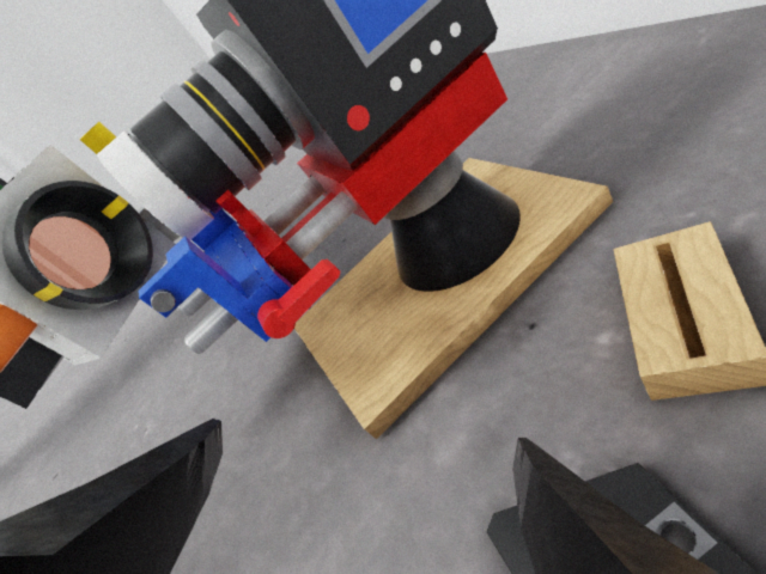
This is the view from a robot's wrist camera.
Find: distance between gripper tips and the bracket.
10.9 centimetres from the fingertips.
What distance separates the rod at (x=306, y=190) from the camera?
Its depth is about 28.1 centimetres.
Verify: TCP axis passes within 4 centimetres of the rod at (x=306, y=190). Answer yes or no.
No.
